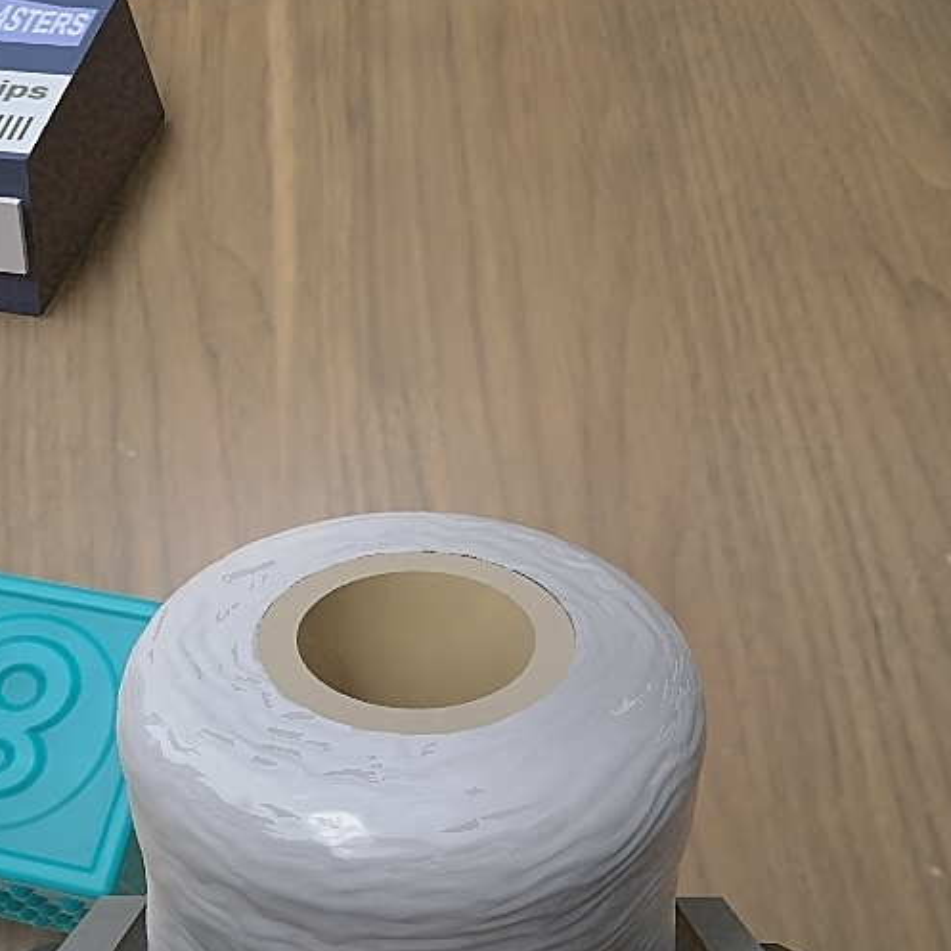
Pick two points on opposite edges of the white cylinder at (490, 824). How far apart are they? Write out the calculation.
True span ≈ 4.1 cm
Edges: (134, 824), (692, 824)
Span in pixels = 692 − 134 = 558 px
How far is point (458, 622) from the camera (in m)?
0.119
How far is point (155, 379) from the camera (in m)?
0.338
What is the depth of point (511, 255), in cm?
34.7
